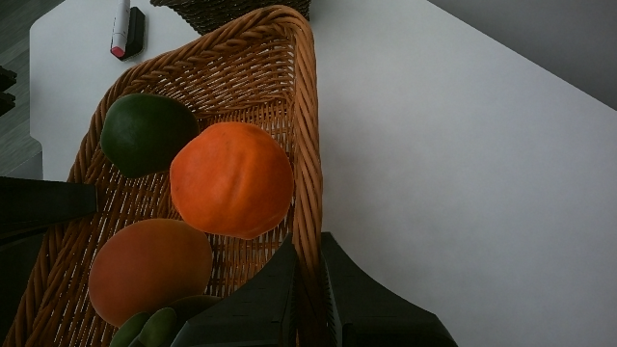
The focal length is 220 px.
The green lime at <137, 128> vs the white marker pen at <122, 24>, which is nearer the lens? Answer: That's the green lime.
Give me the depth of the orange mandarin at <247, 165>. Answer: Around 11.2 centimeters.
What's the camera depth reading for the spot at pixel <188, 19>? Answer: Maybe 26.3 centimeters.
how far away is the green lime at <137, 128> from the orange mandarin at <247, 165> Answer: My estimate is 10.8 centimeters.
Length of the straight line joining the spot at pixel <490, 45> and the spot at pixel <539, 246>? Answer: The distance is about 20.2 centimeters.
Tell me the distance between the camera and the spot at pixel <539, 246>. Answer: I'd say 16.9 centimeters.
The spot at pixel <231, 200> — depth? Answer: Depth: 11.0 centimeters.
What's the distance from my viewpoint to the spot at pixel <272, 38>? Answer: About 16.6 centimeters.
